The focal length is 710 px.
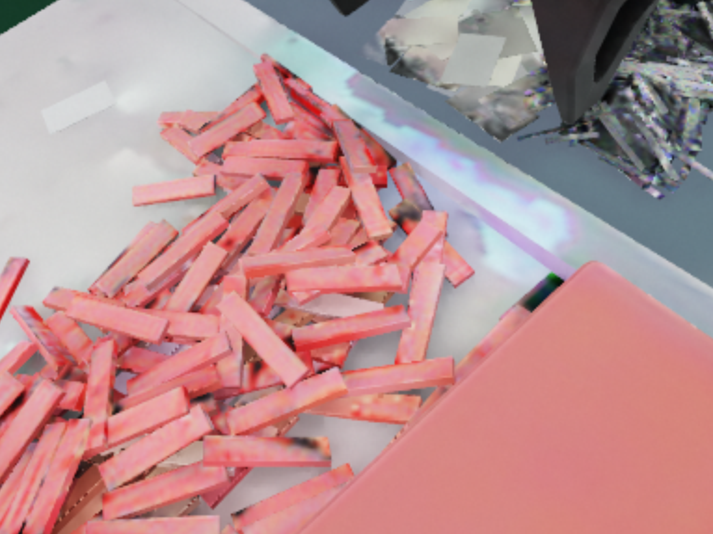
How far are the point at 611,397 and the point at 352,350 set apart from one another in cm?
6.5

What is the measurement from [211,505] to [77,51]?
8.16 inches

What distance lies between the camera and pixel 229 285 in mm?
187

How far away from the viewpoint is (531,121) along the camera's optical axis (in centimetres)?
24.4

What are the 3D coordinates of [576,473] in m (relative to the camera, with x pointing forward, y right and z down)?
(0.143, 0.041, 0.039)

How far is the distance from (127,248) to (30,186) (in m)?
0.057

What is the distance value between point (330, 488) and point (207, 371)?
0.135ft

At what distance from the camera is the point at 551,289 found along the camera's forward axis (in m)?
0.190

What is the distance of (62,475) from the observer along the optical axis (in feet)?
0.516

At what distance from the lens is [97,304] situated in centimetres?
18.7

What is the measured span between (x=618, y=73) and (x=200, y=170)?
0.137 meters

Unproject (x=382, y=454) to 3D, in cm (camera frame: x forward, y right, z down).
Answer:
(14.7, 0.5, 3.7)

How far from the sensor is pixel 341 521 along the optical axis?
140 millimetres

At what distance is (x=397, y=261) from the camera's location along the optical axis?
0.639ft

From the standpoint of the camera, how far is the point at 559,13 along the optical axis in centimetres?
16.8

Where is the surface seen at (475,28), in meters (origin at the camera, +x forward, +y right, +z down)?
(0.275, 0.046, -0.092)

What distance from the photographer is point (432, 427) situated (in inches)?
5.86

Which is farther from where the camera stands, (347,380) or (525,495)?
(347,380)

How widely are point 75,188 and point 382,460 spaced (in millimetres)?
153
